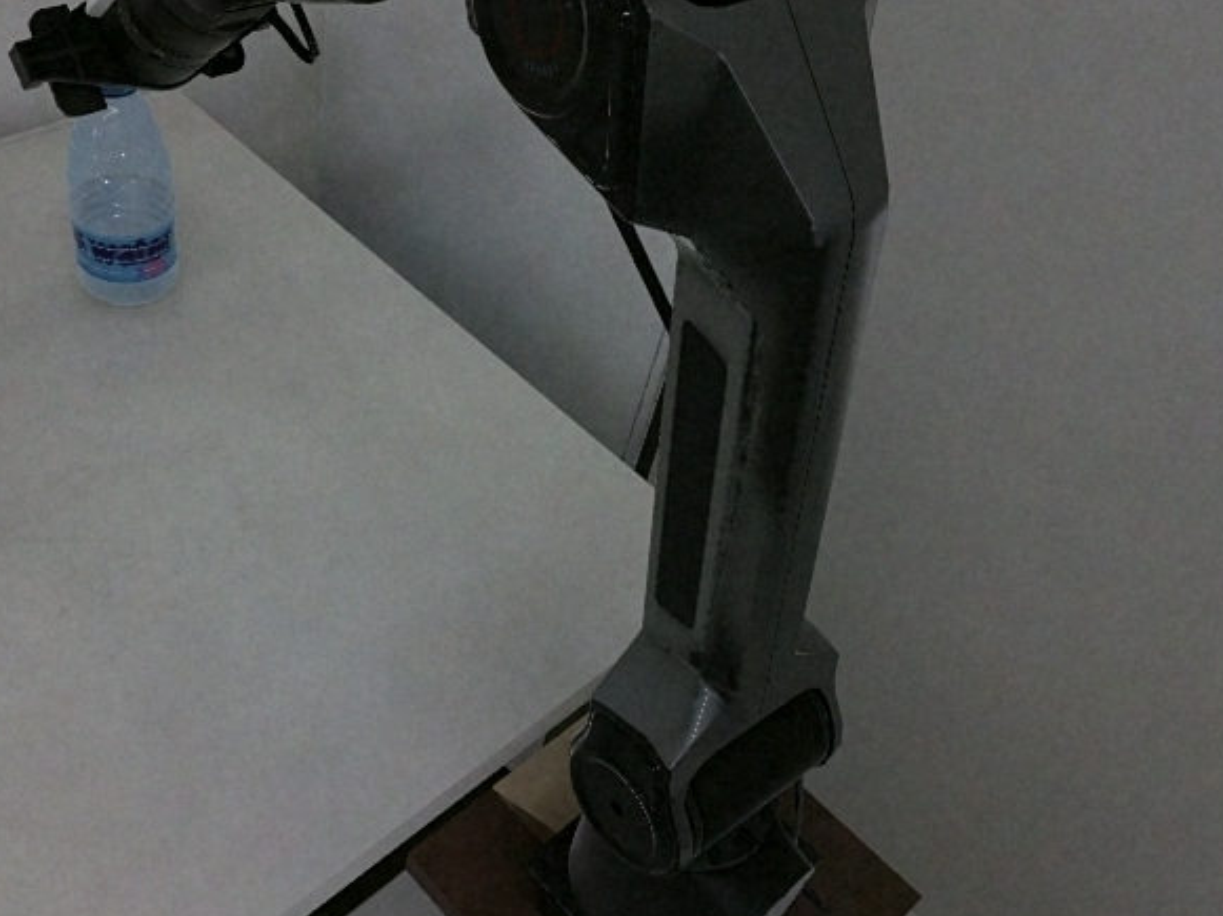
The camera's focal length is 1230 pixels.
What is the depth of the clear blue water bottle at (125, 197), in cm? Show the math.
Physical size ≈ 6.5 cm
Endpoints: (67, 205), (174, 191)
Apparent size = √((174 − 67)² + (205 − 191)²) = 108 px
Depth = focal length × physical size ÷ apparent size = 1230 × 6.5 ÷ 108 = 74.0 cm
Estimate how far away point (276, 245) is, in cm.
87.6
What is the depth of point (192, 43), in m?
0.581
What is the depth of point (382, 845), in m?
0.591
